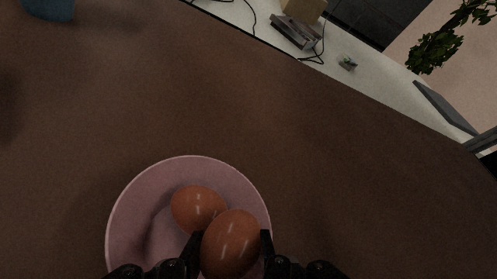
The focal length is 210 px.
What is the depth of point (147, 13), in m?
0.387
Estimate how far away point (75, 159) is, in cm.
18.8
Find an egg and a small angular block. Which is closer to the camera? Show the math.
Egg: at (228, 254), depth ~ 12.6 cm
Small angular block: at (349, 66), depth ~ 73.1 cm
Compare the depths: 12.6 < 73.1
Closer to the camera: egg
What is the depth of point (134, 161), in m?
0.210
